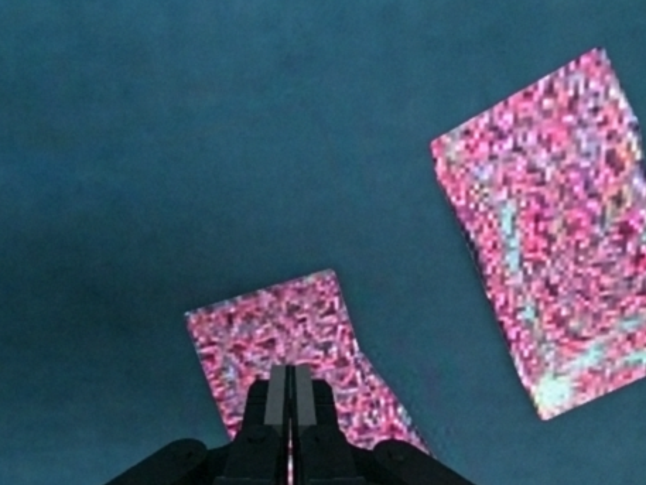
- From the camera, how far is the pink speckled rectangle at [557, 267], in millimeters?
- 263 millimeters
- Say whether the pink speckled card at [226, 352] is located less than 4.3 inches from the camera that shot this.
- No
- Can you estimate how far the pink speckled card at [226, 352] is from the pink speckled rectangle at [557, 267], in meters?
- 0.184 meters
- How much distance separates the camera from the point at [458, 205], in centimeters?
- 25.2 centimeters
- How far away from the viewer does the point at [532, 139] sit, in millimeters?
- 247 millimeters
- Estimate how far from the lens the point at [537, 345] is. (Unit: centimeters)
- 27.4 centimeters
